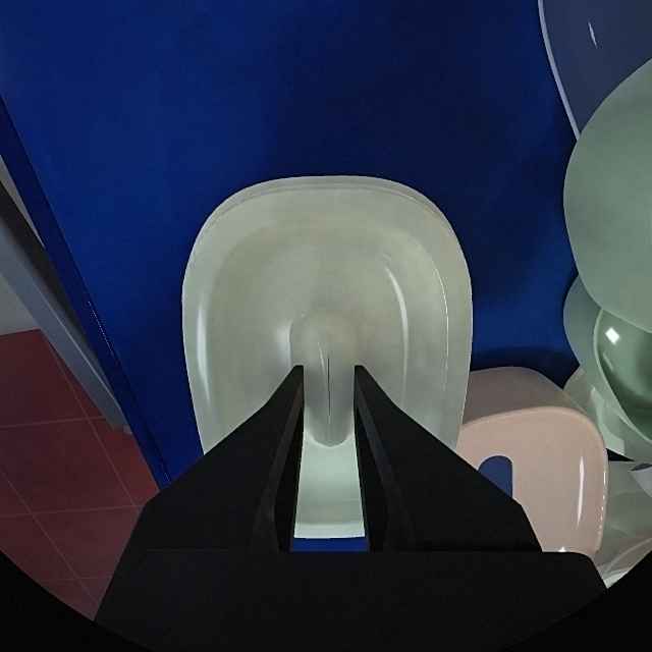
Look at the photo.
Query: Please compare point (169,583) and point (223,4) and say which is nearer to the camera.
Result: point (169,583)
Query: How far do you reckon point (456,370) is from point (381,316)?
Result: ~3.1 centimeters
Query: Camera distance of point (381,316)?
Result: ~12.6 centimeters
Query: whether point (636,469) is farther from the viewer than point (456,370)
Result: yep
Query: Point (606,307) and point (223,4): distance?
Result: ~17.4 centimeters
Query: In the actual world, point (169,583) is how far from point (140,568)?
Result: ~0.5 centimeters
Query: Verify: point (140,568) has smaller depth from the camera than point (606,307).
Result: yep
